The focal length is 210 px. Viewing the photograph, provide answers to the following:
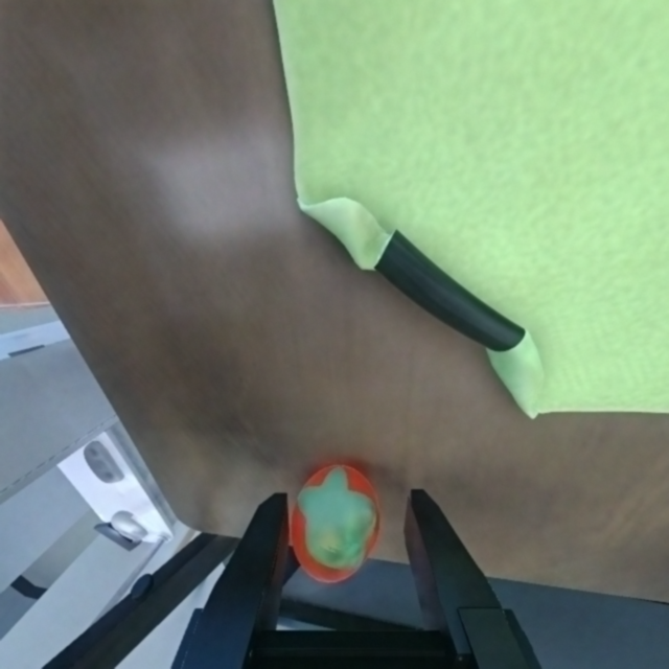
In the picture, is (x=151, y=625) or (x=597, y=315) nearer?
(x=597, y=315)

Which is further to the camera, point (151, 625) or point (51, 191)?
point (151, 625)

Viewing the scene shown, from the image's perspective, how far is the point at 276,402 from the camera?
0.331 feet

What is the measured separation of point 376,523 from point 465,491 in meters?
0.052

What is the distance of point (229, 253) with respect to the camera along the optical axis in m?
0.076

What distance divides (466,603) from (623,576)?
138 mm

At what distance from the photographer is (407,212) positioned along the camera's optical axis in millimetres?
62

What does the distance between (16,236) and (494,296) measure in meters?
0.184

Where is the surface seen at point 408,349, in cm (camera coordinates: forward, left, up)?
(8.1, -2.8, -0.6)

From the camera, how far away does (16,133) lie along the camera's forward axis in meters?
0.071

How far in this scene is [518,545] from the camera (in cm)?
11.6

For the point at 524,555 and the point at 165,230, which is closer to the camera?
the point at 165,230

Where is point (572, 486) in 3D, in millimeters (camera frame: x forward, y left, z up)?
(95, -107, -68)

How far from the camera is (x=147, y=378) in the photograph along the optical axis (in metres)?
0.107

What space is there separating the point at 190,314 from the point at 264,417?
5.9 cm

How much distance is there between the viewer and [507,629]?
56 mm

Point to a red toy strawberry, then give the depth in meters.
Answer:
(349, 502), 0.086 meters

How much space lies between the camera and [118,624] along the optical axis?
4.92 inches
